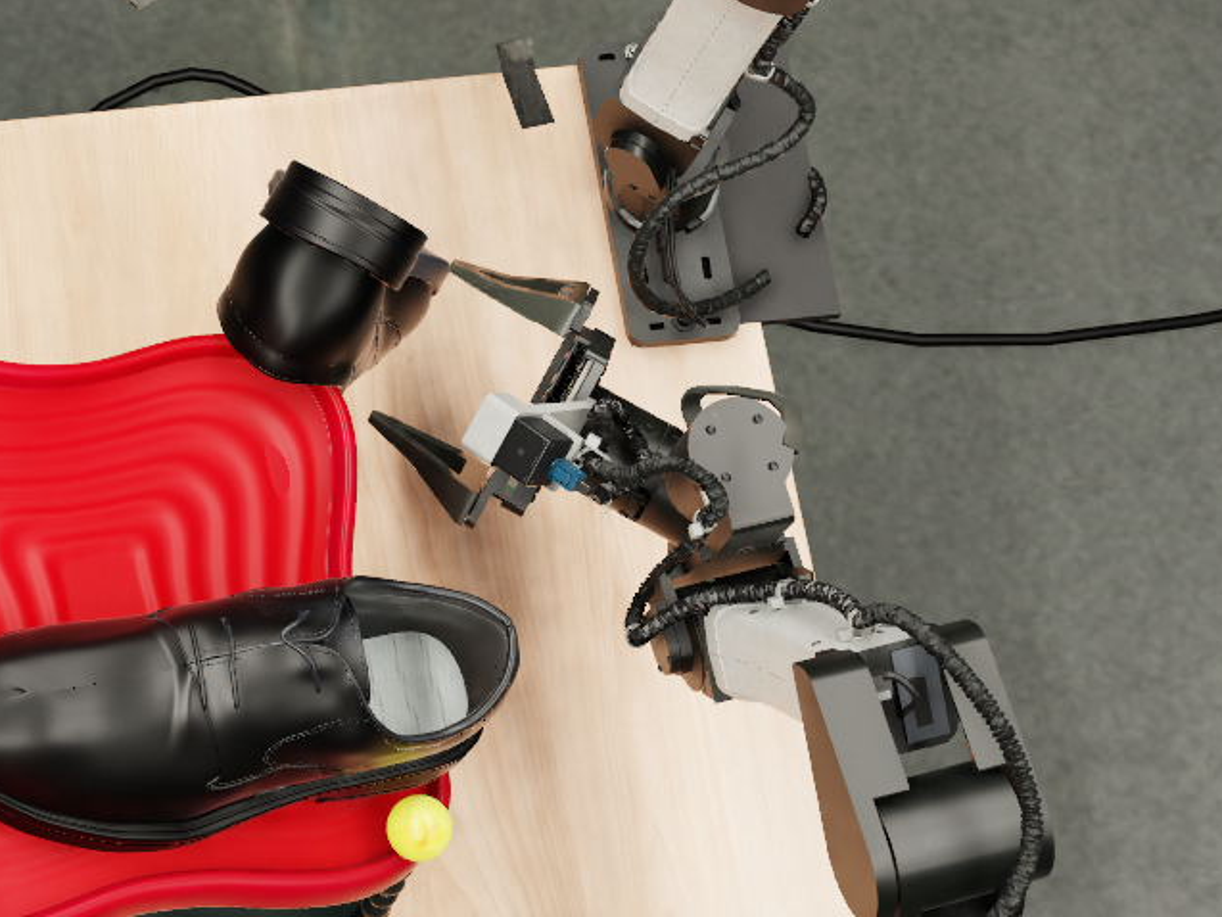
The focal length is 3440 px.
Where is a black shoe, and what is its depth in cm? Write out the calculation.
Location: (323, 712)
Edges: (200, 600), (239, 824)
Span in the image = √((239 - 200)² + (824 - 600)²) = 227 px
Physical span ≈ 10.8 cm
Distance from the camera = focal length · physical span / span in the image = 3440 · 10.8 / 227 = 163.7 cm
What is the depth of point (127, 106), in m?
2.870
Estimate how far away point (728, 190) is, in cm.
213.3
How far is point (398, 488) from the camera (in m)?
2.036
